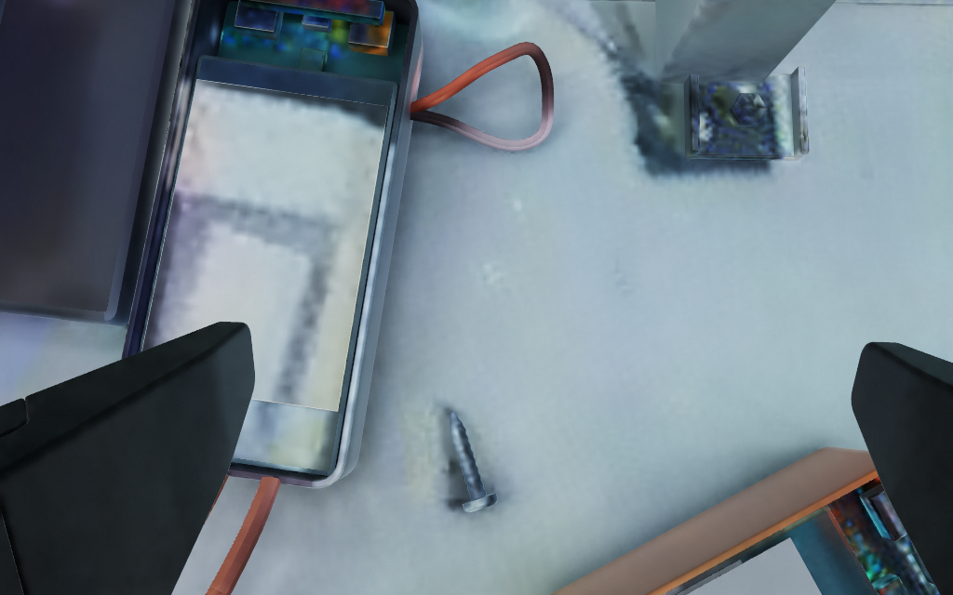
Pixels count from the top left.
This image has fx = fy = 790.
Measured against the surface at x=100, y=247 and the small screw, the gripper tips sit closer to the small screw.
The separation between the fingertips and the surface at x=269, y=213 measures 14cm.
Only counting the approach direction, the surface at x=851, y=523 is forward of the fingertip plane by 8cm.
Laterally, the surface at x=851, y=523 lies away from the gripper tips by 9cm to the right.
